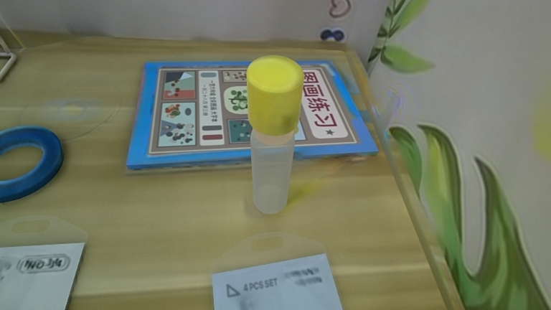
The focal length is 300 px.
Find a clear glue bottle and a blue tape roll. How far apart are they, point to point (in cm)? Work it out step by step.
Clear glue bottle: pixel (264, 150), depth ≈ 17.0 cm
Blue tape roll: pixel (22, 137), depth ≈ 25.0 cm
Gap in the image plane ≈ 20.7 cm
Depth gap = 25.0 − 17.0 = 8.0 cm
Distance = √(gap in the image plane² + depth gap²) = √(20.7² + 8.0²) = 22.2 cm
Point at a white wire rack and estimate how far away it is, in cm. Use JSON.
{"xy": [5, 69], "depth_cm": 30.1}
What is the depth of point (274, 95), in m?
0.136
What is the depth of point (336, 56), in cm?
36.8
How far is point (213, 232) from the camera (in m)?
0.220
